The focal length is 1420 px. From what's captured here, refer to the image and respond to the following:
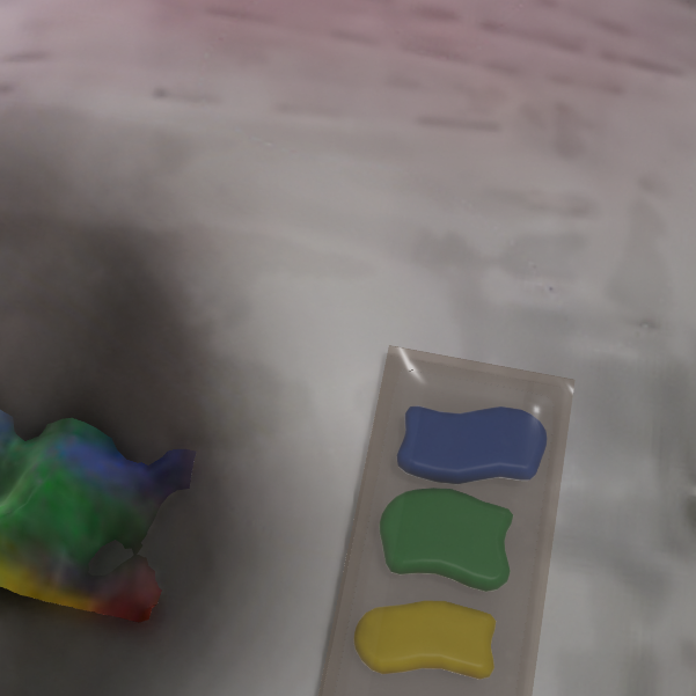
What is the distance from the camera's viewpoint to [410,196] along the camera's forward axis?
0.800 feet

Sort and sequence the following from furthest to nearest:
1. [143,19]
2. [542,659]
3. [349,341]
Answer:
[143,19] > [349,341] > [542,659]

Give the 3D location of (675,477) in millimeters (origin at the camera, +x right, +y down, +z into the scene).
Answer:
(52, 20, 223)

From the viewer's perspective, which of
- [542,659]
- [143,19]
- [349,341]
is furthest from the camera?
[143,19]

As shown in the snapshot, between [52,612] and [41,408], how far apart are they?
0.03m

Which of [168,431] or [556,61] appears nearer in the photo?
[168,431]

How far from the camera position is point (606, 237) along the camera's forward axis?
9.55 inches

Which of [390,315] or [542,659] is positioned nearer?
[542,659]

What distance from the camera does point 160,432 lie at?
8.71 inches

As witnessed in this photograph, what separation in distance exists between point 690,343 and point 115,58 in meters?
0.11

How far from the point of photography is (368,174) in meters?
0.24

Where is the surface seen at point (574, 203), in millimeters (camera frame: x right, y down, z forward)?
(39, -25, 245)

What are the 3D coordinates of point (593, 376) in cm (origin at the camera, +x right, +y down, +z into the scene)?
(4.0, 0.5, 23.1)

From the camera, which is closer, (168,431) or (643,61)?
(168,431)

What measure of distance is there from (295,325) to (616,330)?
0.05m

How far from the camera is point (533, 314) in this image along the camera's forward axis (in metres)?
0.23

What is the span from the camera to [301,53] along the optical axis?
10.02 inches

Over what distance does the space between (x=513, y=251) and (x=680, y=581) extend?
6.2 cm

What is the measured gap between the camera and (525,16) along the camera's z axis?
0.26 metres

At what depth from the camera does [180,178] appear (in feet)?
0.79

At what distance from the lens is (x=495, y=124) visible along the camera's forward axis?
0.826 ft

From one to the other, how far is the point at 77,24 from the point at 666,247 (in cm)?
11.0

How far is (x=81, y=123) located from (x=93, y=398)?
0.05 meters
